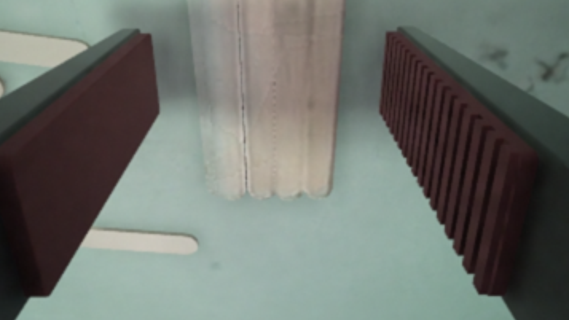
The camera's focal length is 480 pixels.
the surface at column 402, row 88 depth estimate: 10.4 cm
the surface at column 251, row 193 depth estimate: 16.8 cm
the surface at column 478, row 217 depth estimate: 6.5 cm
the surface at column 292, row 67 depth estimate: 14.1 cm
